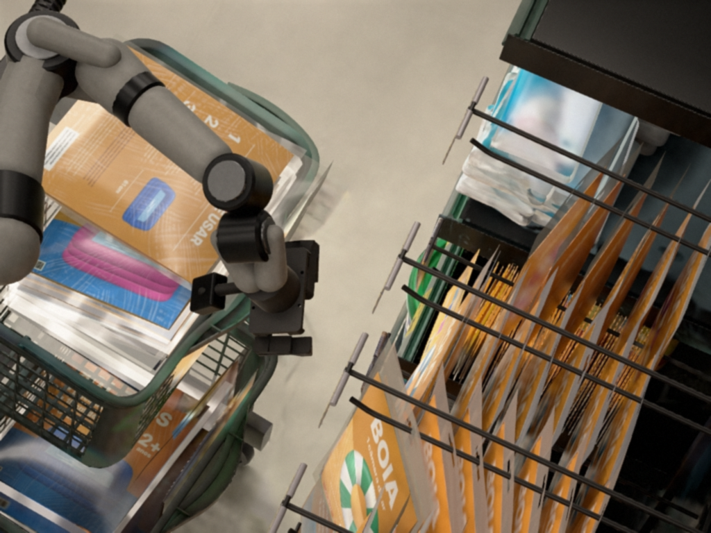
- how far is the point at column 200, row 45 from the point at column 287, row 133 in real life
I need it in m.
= 1.25
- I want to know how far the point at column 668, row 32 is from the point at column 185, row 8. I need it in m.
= 2.01
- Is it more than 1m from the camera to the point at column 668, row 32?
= Yes
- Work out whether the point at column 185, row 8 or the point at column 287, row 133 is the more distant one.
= point at column 185, row 8
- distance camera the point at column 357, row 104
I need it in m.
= 4.16
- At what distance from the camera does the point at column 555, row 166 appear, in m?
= 2.48
